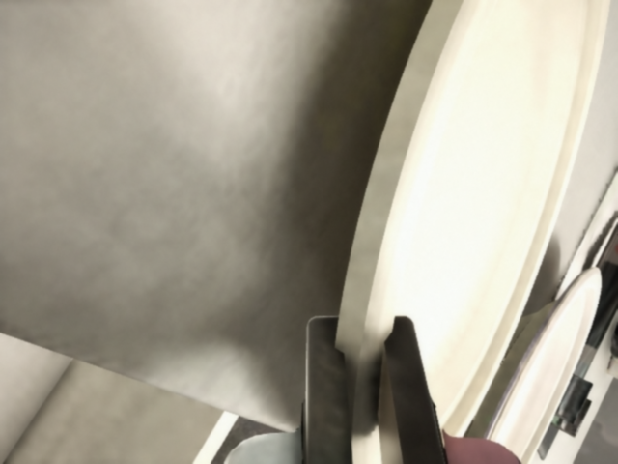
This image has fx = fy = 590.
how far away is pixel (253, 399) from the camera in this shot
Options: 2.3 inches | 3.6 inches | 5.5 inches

5.5 inches

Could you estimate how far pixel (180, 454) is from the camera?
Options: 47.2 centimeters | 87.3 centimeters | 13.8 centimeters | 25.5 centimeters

25.5 centimeters

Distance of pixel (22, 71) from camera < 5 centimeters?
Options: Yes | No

No

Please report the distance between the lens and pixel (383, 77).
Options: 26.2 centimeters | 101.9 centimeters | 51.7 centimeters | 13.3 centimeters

13.3 centimeters

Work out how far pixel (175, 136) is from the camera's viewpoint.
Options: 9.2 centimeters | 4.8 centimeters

9.2 centimeters

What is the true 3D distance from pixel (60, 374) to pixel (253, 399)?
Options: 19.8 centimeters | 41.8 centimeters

19.8 centimeters

